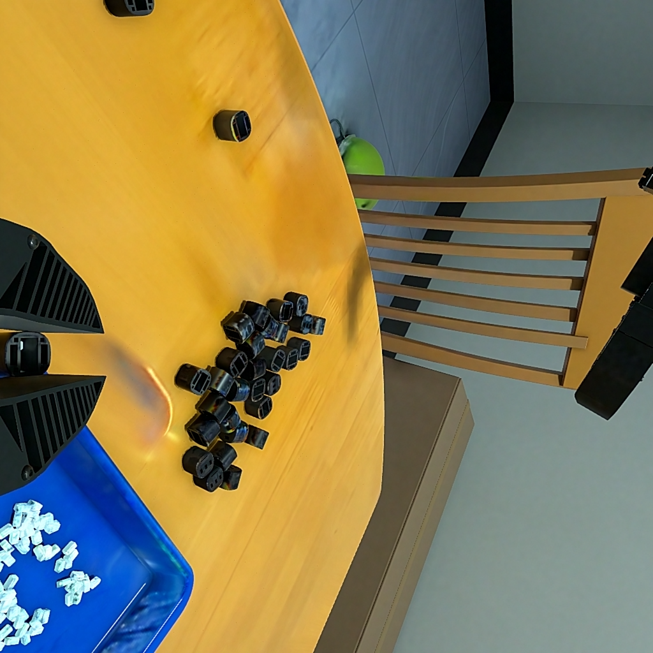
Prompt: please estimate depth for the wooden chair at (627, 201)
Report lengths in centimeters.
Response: The wooden chair at (627, 201) sits about 84.2 centimeters away.

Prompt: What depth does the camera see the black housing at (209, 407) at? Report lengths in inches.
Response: About 12.7 inches from the camera.

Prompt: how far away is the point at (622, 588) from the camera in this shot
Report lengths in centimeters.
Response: Around 164.8 centimeters.

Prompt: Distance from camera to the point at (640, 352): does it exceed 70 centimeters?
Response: no

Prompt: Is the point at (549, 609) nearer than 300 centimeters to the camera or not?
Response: yes

